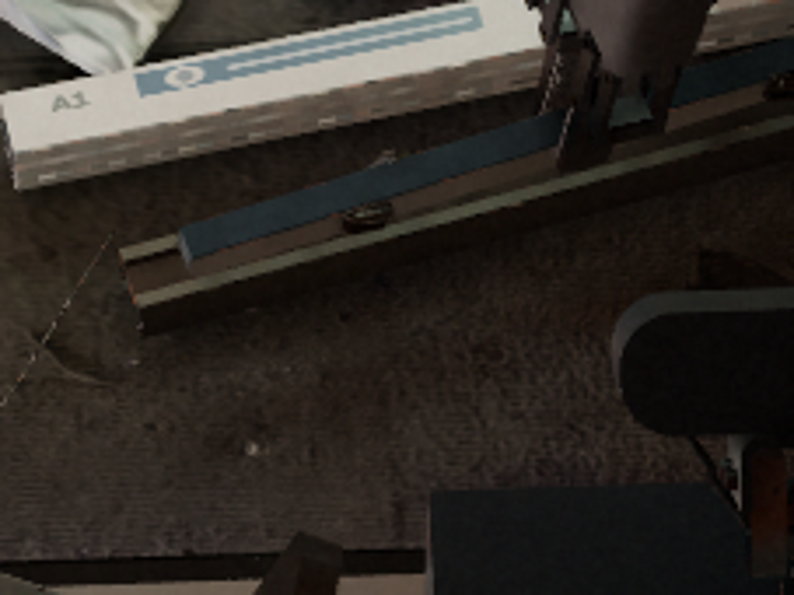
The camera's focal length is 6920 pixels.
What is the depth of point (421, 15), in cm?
316.1
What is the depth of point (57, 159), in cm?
314.8
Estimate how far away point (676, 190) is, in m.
3.155
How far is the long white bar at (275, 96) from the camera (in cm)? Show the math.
Actual size ≈ 4.5 cm
Endpoints: (265, 42), (284, 136)
Size in pixels = √((284 − 265)² + (136 − 42)²) = 96 px
Depth = focal length × actual size / size in pixels = 6920 × 4.5 / 96 = 324.4 cm
